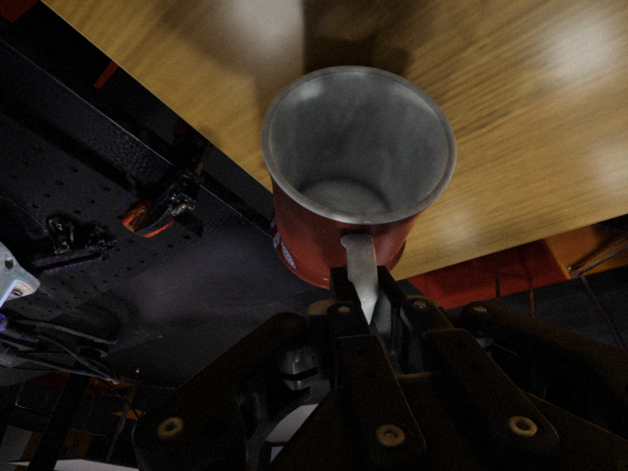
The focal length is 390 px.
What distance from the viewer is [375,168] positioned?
251mm

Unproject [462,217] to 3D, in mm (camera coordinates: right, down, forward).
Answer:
(126, -16, 326)

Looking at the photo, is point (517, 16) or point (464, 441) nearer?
point (464, 441)

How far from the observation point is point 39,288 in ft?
1.505

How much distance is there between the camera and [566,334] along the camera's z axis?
0.109m

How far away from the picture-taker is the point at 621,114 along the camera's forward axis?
23.8cm

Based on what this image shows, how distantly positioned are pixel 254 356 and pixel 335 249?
0.098m

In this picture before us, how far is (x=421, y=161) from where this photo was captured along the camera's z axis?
0.683 feet

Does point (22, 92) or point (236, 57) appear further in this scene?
point (22, 92)

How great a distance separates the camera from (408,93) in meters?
0.199

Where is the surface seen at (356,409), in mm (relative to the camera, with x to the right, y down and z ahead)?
(9, 35, 79)

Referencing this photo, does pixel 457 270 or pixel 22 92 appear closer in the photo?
pixel 22 92

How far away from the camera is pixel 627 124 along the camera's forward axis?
0.244 m

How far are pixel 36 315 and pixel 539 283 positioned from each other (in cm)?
193.2

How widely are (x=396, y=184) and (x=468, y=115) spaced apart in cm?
6.5

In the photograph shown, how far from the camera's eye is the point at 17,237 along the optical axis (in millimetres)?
371

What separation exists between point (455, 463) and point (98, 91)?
0.961 ft

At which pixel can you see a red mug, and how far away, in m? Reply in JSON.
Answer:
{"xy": [343, 183], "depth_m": 0.272}
